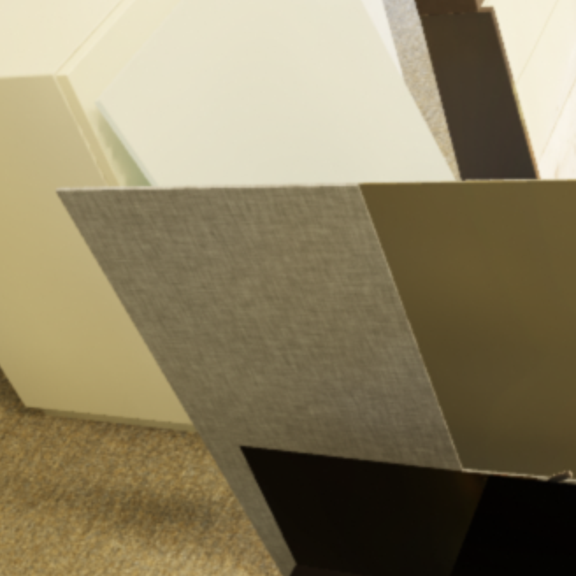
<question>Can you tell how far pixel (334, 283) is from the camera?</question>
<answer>Around 1.25 metres</answer>
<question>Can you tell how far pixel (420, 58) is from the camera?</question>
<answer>Around 2.86 metres</answer>
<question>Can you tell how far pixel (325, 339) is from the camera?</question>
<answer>Around 1.32 metres</answer>
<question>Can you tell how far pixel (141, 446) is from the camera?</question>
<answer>Around 2.13 metres</answer>
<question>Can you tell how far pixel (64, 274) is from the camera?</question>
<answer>Around 1.92 metres</answer>
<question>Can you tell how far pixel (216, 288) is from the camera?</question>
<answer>Around 1.32 metres</answer>
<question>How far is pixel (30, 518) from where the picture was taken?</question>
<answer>Around 2.07 metres</answer>
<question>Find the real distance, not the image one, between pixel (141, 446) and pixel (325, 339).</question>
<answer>Around 0.89 metres</answer>
